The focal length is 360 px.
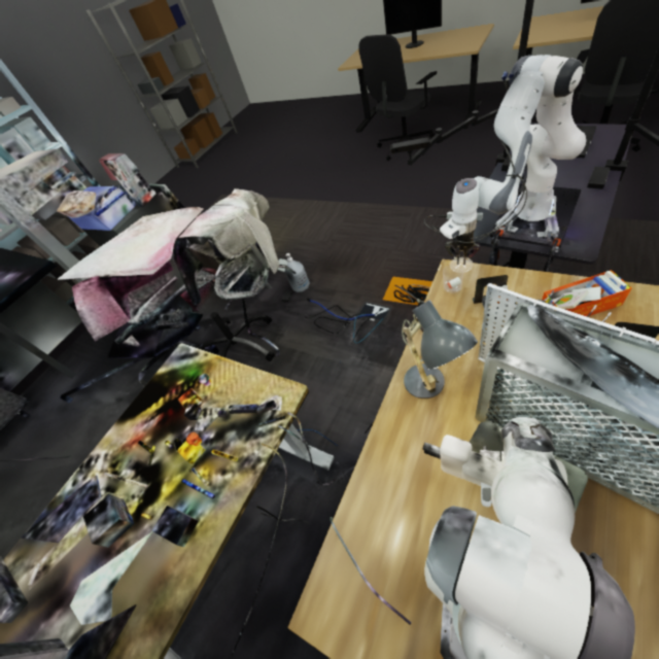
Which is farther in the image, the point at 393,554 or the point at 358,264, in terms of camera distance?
the point at 358,264

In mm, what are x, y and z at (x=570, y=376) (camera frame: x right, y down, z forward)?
(580, 113, 857)

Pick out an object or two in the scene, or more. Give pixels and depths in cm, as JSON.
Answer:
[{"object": "glossy gray sheet", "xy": [627, 376], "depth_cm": 79.7}, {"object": "desk lamp", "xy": [437, 339], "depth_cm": 90.3}]

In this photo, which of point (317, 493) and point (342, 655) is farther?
point (317, 493)

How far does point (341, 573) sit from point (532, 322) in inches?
35.51

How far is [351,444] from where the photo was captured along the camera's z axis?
2.046 m

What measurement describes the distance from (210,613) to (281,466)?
0.725m

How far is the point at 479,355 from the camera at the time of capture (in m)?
1.350

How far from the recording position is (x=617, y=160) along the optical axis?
1822 mm

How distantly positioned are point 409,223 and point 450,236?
6.417 feet

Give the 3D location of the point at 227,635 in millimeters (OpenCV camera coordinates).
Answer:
(-468, 1399, 1629)

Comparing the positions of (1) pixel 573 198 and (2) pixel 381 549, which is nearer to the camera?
(2) pixel 381 549

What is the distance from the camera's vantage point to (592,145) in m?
2.017

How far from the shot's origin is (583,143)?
1358 millimetres

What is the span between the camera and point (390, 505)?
3.701 ft

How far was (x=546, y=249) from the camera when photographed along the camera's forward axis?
5.352ft

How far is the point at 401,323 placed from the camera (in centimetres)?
249.8

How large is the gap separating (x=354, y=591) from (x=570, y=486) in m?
0.670
